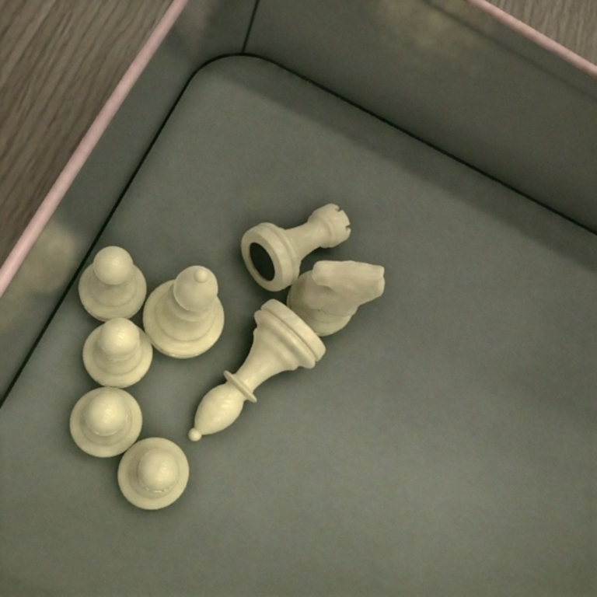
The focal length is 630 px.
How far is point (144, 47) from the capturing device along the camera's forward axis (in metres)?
0.121

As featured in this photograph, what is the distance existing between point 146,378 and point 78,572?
45mm

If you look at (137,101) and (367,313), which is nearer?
(137,101)

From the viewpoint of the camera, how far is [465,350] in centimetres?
18.2

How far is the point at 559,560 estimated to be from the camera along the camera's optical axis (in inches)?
6.75

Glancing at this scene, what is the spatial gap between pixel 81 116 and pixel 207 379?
0.083 metres

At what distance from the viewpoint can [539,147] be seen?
0.185 m

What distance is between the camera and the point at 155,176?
0.172 meters

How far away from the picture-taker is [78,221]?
138 mm

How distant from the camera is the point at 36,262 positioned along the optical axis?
122 millimetres

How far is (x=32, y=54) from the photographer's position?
178 mm

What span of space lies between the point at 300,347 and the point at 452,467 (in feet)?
0.188

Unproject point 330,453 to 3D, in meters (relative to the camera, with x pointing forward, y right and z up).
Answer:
(0.163, 0.008, -0.040)

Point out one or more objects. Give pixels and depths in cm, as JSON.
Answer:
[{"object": "white chess bishop", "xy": [186, 320], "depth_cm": 14.1}, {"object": "white chess rook", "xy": [268, 260], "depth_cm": 16.1}, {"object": "white chess pawn", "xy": [106, 410], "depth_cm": 12.7}]

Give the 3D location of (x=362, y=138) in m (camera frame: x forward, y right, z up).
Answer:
(0.194, 0.020, 0.049)

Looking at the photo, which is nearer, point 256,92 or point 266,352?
point 266,352

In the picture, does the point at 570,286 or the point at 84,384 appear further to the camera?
the point at 570,286

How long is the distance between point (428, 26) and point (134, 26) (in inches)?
3.46
